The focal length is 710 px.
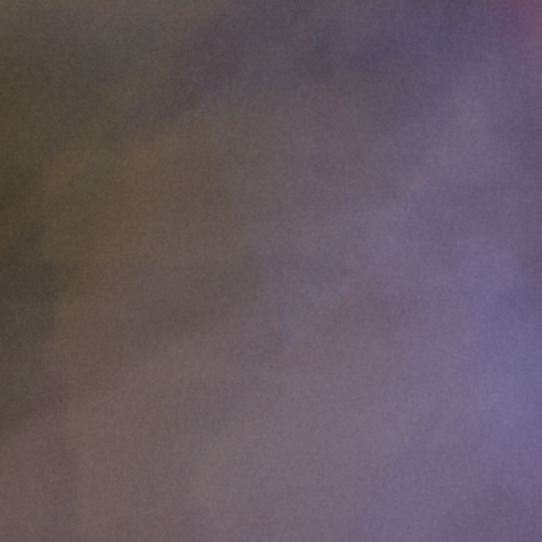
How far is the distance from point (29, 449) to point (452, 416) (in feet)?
0.130

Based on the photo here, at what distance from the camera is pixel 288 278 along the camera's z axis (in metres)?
0.070

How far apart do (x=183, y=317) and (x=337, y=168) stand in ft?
0.070

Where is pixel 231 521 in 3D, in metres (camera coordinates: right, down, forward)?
(-0.004, 0.023, 0.063)

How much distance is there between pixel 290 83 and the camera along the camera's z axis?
3.00 inches

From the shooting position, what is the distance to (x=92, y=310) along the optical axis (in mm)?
70

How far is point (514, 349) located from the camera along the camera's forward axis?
6.6 centimetres

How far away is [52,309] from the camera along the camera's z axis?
0.070 meters

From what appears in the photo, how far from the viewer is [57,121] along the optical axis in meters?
0.076

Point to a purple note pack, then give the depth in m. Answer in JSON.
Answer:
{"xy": [280, 353], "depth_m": 0.068}

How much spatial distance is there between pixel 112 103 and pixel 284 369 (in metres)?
0.033

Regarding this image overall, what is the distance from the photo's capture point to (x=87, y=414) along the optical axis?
67 millimetres

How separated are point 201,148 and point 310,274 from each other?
1.7cm

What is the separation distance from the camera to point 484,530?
0.202 ft

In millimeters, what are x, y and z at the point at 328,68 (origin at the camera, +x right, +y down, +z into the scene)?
(6, -21, 76)
